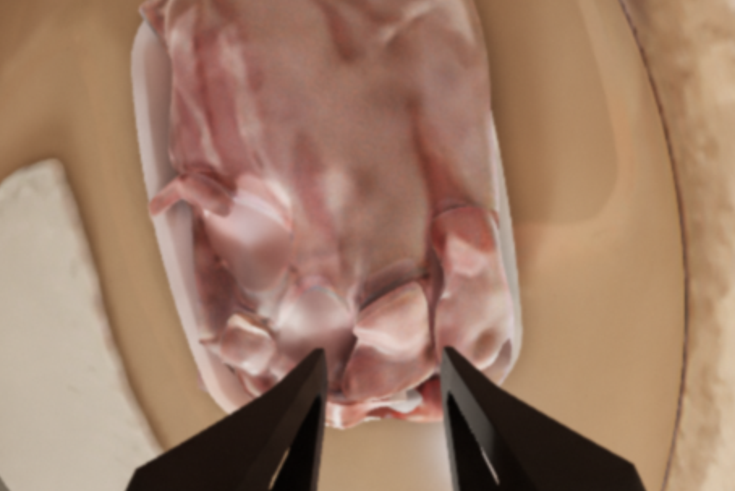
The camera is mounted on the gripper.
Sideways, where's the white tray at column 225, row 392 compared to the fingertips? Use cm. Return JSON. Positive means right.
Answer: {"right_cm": -7.0}
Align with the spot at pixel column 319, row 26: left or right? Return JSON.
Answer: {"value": "left"}
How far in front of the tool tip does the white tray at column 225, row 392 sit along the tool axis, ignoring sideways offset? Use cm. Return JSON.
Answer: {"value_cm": 1.4}
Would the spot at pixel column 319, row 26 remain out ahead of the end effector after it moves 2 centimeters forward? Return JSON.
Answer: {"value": true}
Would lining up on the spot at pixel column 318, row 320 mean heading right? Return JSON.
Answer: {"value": false}
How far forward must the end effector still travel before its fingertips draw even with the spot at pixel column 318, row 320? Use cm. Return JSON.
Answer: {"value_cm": 1.7}
